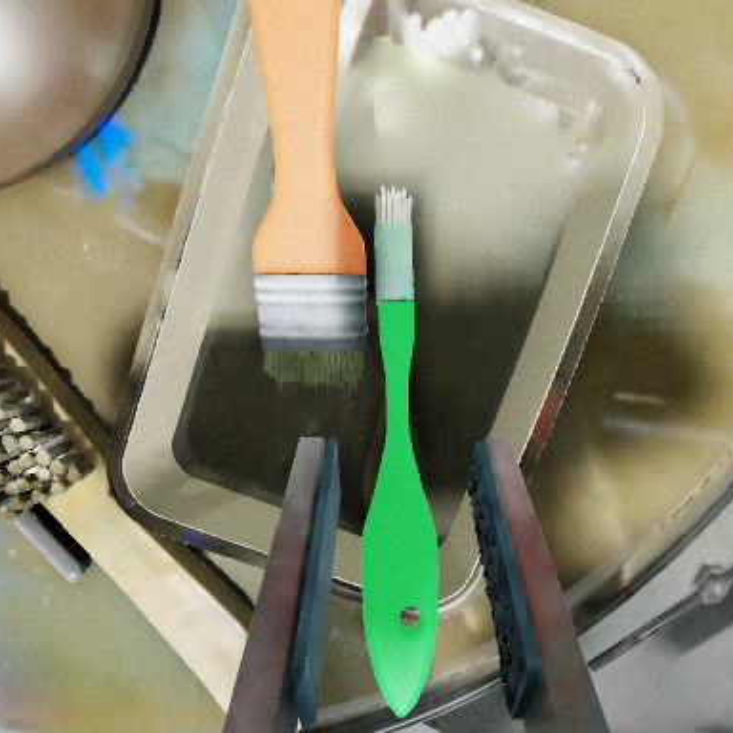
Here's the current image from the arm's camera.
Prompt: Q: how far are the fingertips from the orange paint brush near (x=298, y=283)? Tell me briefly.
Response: The orange paint brush near (x=298, y=283) is 0.07 m away.

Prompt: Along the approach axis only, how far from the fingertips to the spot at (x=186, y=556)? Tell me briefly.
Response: 0.02 m.

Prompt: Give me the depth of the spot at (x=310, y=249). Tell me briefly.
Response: About 0.15 m.

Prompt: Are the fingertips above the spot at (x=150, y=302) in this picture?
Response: Nope.

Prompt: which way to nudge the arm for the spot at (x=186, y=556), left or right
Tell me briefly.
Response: Easy: left.

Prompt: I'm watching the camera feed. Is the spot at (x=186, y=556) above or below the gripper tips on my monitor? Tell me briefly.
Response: The spot at (x=186, y=556) appears below the gripper tips in the 2D image.

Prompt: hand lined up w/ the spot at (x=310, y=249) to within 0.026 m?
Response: nope

